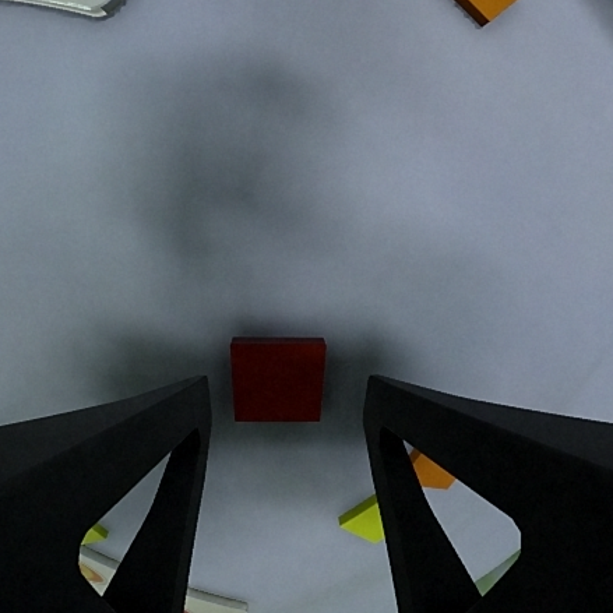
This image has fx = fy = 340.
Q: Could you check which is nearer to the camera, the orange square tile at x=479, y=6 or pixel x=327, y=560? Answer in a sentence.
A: Of the orange square tile at x=479, y=6 and pixel x=327, y=560, the lower depth value goes to the orange square tile at x=479, y=6.
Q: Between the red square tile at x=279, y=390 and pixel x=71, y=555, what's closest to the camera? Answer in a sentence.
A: Of pixel x=71, y=555 and the red square tile at x=279, y=390, the one nearer the lens is pixel x=71, y=555.
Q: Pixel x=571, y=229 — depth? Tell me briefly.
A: The distance between the lens and pixel x=571, y=229 is 92 millimetres.
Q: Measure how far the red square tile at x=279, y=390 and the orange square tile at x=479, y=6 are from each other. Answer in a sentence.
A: distance from the red square tile at x=279, y=390 to the orange square tile at x=479, y=6 is roughly 131 millimetres
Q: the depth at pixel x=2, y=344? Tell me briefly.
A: The z-distance from the camera to pixel x=2, y=344 is 84 millimetres.
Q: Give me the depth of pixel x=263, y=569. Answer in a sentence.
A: From the viewpoint of this photo, pixel x=263, y=569 is 132 millimetres away.
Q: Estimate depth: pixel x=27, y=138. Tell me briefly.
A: Pixel x=27, y=138 has a depth from the camera of 66 millimetres.
